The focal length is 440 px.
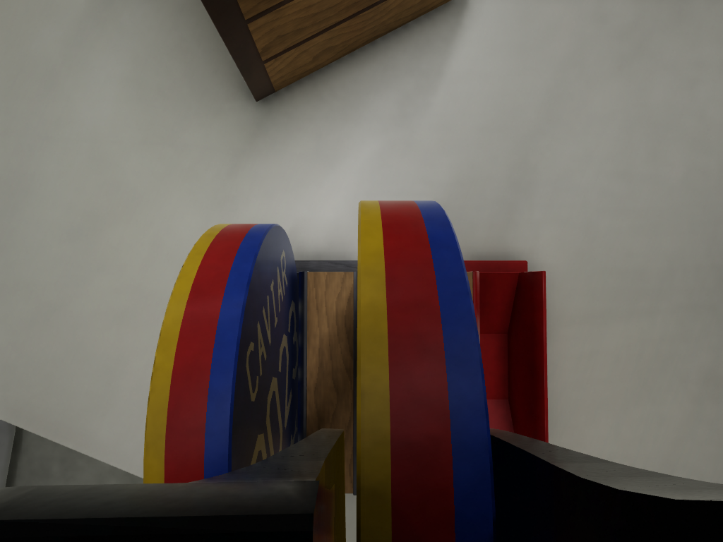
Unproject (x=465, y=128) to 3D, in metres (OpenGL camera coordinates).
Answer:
(0.057, 0.078, -0.243)

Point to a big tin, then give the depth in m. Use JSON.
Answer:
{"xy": [418, 477], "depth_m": 0.064}

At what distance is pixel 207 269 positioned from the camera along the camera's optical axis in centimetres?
12.1

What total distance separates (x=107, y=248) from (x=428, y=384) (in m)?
0.227

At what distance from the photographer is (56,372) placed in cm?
23.6

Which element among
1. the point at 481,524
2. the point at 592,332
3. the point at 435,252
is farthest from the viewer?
the point at 592,332

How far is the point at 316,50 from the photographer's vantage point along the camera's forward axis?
0.224 m

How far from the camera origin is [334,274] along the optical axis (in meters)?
0.193

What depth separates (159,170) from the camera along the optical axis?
24.1cm

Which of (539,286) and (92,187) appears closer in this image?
(539,286)

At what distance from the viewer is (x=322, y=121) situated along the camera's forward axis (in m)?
0.242

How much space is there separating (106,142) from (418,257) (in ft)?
0.746

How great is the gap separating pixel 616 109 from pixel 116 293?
11.42 inches

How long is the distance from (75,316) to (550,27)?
30.3 cm

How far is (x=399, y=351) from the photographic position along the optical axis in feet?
0.233

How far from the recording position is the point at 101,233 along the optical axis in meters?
0.239

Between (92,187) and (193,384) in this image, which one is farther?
(92,187)

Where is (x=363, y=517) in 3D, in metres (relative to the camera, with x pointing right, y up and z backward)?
(0.000, -0.035, -0.063)
